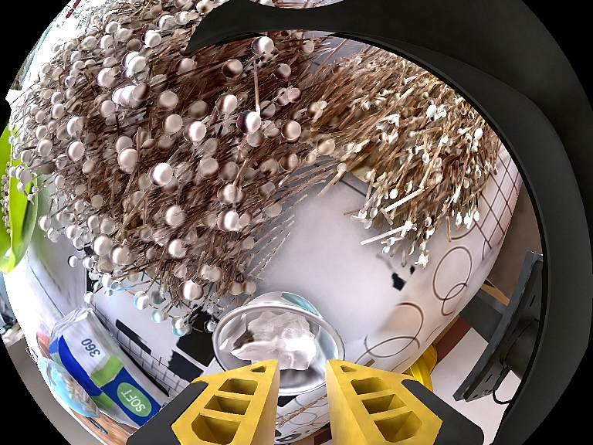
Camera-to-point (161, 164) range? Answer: It's 77 millimetres away.
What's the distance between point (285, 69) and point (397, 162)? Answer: It's about 87 millimetres.
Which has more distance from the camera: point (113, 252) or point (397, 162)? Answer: I'd go with point (397, 162).
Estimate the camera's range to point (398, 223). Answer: 136 millimetres or so.
